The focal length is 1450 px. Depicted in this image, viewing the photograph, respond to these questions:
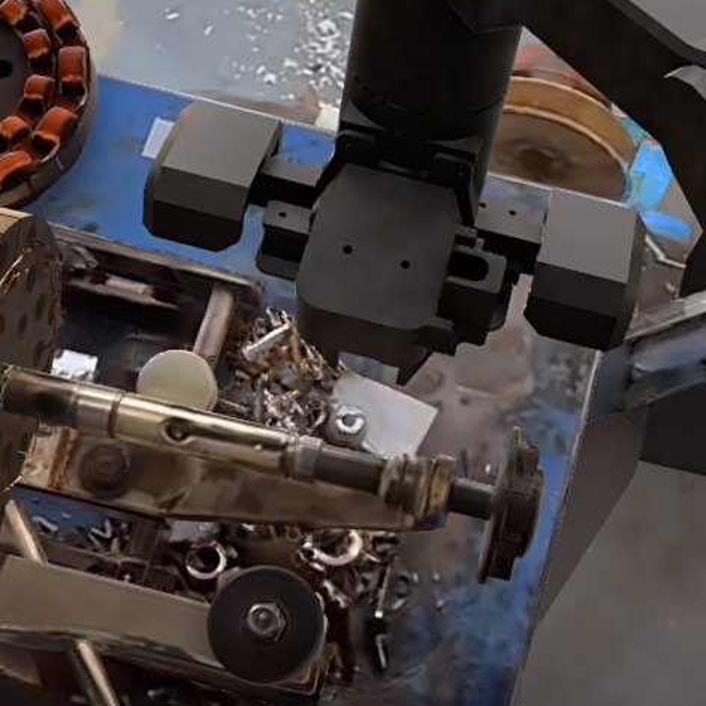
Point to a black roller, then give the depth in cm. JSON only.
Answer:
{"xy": [308, 617], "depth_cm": 43.2}

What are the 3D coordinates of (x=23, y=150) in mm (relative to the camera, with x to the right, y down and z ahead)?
(-152, -93, 671)

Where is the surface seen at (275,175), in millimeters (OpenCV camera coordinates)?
(-29, -67, 549)

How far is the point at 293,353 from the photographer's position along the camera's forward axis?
674 millimetres

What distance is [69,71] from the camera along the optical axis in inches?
26.55

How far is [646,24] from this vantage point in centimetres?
30.2

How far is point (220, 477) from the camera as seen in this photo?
58.8cm

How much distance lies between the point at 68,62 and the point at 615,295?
11.63 inches

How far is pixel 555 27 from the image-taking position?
0.349 m

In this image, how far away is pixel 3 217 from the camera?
0.492m

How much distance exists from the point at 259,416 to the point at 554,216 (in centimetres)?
18.6

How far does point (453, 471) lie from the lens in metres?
0.491

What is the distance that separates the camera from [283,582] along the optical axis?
0.435 meters
